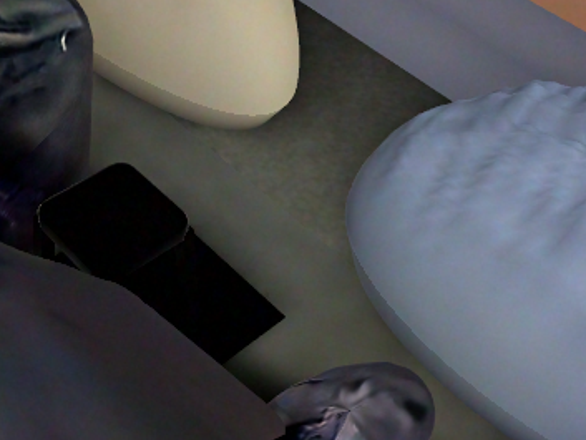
Range to the spot at column 88, row 425 (cm)? Leave out the unit.

147

Estimate the camera's range to the spot at column 291, row 113. Give it in cm. Leave out the unit.

321

What is the distance between the camera and the spot at column 117, row 316 (cm)? Leave out the unit.

180

I need the actual distance from the spot at column 317, row 183 to the spot at column 291, row 113, not the on-screen one. Give it in cm. Leave out the unit.

36

The spot at column 274, row 324 or the spot at column 4, row 435, farther from camera?

spot at column 274, row 324

Which is nearest the camera out of the spot at column 317, row 183 and the spot at column 183, row 344?

spot at column 183, row 344

What's the 3D distance the spot at column 117, row 316 to the spot at column 88, row 425 (cm)? Leave out the unit.

37

